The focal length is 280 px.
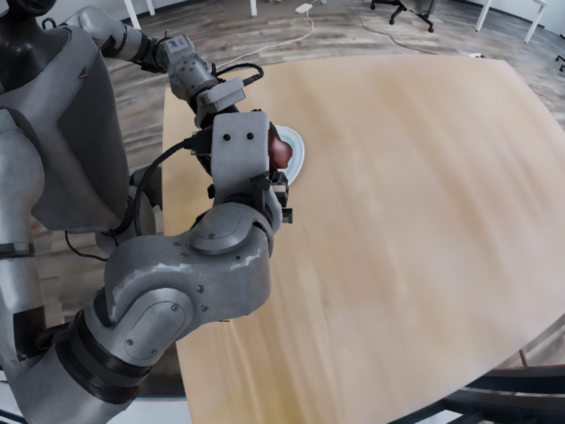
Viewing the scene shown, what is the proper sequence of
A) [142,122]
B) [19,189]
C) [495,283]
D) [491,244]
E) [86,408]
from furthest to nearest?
[142,122] → [491,244] → [495,283] → [19,189] → [86,408]

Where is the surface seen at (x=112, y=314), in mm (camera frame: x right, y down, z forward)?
(-92, 56, 127)

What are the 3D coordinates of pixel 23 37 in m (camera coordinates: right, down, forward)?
(-0.259, -0.174, 0.158)

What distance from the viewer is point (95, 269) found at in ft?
3.929

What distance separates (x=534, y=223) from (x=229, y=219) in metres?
0.647

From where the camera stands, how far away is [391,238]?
45.0 cm

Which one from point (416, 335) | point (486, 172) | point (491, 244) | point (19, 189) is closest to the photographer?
point (19, 189)

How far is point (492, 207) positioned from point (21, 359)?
28.30 inches

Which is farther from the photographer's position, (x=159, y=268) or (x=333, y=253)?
(x=333, y=253)

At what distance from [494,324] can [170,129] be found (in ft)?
2.468

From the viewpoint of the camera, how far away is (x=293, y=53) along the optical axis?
193.8cm

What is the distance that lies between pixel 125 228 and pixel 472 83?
38.38 inches

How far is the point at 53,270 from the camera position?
1187 millimetres

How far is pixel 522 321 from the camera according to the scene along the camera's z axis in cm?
36.2

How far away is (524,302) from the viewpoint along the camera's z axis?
0.378 meters

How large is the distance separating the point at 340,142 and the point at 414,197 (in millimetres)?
180

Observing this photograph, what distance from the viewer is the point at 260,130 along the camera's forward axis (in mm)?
223

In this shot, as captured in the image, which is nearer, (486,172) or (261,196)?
(261,196)

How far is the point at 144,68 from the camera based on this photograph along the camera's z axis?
1.482 feet

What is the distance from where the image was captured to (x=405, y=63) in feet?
2.233

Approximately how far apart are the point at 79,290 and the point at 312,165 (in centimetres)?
134.2

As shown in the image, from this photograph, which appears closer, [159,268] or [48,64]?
[159,268]

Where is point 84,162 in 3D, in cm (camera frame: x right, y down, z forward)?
(-21.7, -5.5, 25.5)
